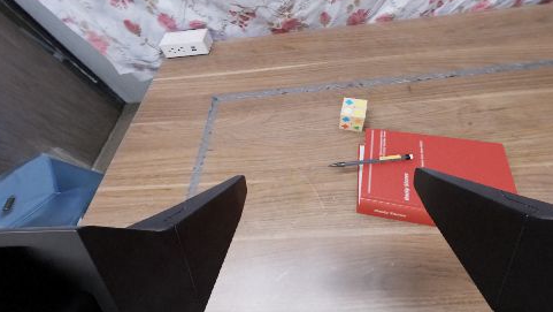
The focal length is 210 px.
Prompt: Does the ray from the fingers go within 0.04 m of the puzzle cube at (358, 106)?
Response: Nope

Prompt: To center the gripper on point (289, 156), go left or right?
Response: left

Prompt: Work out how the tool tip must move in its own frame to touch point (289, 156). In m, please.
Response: left: 0.049 / down: 0.119 / forward: 0.322

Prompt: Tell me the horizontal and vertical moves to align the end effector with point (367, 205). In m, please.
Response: right: 0.091 / down: 0.160

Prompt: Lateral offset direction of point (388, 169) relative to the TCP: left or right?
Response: right

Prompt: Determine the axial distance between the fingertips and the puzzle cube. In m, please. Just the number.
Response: 0.351

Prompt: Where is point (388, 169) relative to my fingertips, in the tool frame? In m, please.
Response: right: 0.133 / down: 0.112 / forward: 0.247

